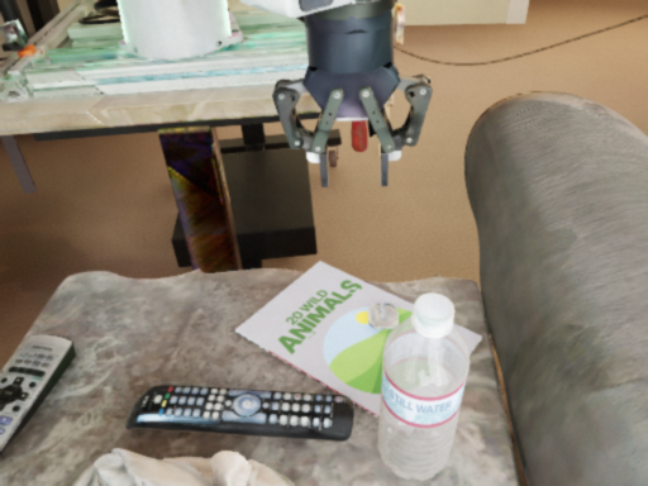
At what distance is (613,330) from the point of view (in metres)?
0.45

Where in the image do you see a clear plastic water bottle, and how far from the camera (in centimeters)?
[428,389], 40.4 centimeters

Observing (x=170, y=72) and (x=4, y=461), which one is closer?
(x=4, y=461)

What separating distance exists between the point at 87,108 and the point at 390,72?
495 millimetres

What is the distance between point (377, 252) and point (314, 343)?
42.68 inches

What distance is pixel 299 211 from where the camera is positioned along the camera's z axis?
150.0 centimetres

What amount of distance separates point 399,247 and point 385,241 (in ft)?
0.17

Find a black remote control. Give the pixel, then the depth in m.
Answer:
(301, 408), 0.531 m

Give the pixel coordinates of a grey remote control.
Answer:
(51,353)

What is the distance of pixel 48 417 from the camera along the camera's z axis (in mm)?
573

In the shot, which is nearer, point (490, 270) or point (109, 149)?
point (490, 270)

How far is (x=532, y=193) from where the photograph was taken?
63.6 cm

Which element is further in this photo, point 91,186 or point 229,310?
point 91,186

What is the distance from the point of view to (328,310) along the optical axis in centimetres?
67.0

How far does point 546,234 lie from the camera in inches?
22.55

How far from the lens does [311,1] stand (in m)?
0.41

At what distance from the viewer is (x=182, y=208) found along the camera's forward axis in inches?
35.84

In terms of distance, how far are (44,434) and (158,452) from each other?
0.12 meters

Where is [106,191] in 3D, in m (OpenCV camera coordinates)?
(-0.769, -0.182, 2.048)

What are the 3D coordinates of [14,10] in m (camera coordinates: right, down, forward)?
(-0.550, -0.413, 1.027)
